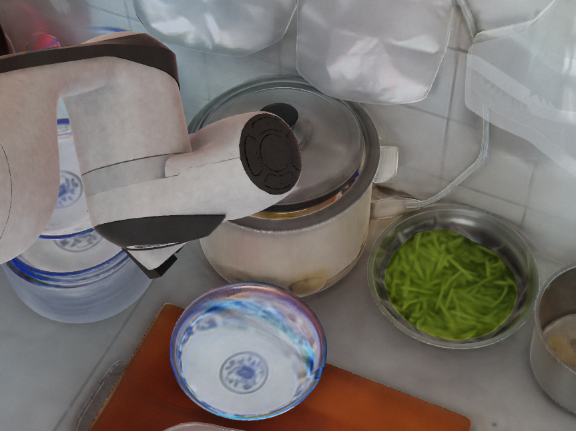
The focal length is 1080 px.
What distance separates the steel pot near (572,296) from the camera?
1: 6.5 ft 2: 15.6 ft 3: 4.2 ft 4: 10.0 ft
3
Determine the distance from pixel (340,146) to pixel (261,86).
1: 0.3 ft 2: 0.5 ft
2
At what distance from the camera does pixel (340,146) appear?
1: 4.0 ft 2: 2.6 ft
1
